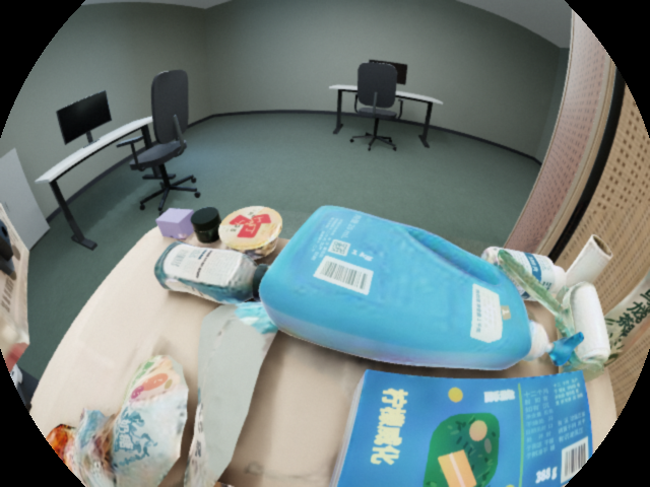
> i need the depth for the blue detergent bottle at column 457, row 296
0.139 m
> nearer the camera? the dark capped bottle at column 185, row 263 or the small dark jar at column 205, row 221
The dark capped bottle
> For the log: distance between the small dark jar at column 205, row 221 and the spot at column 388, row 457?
0.286 m
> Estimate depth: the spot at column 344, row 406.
0.148 m
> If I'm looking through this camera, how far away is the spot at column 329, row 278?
0.151 m
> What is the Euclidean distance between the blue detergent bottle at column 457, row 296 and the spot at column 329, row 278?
0.089 m
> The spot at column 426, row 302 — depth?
0.136 m
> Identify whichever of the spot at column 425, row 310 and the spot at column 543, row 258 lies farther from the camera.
The spot at column 543, row 258
